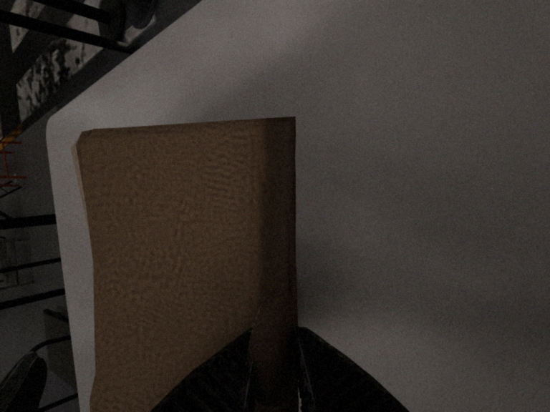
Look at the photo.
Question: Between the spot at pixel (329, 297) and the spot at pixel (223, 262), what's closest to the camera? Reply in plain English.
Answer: In the depth comparison of the spot at pixel (329, 297) and the spot at pixel (223, 262), the closer one is the spot at pixel (223, 262).

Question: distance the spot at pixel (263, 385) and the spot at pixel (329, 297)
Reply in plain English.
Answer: The actual distance between the spot at pixel (263, 385) and the spot at pixel (329, 297) is close to 164 mm.

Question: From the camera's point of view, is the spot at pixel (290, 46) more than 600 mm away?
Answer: No

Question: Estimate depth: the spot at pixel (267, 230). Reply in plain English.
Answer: Along the camera's viewing axis, the spot at pixel (267, 230) is 119 mm out.

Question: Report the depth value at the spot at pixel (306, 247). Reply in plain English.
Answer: The depth at the spot at pixel (306, 247) is 268 mm.

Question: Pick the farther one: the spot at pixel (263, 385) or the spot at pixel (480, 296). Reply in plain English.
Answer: Of the spot at pixel (263, 385) and the spot at pixel (480, 296), the more remote from the camera is the spot at pixel (480, 296).

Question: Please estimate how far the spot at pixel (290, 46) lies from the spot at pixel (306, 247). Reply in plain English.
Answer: Between the spot at pixel (290, 46) and the spot at pixel (306, 247), the distance is 153 mm.

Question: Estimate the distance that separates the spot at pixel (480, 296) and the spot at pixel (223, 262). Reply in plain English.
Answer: The segment joining the spot at pixel (480, 296) and the spot at pixel (223, 262) has a length of 152 mm.

